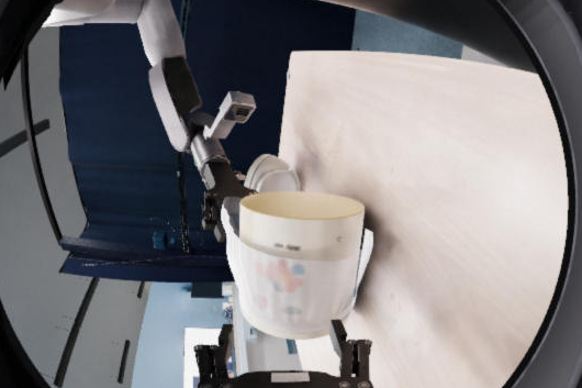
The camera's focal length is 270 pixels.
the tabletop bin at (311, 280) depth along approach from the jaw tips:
0.038m
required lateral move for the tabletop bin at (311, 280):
right
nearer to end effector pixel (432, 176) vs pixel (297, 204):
pixel (297, 204)
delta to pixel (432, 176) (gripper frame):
right: 0.110m, up: 0.113m and forward: 0.006m
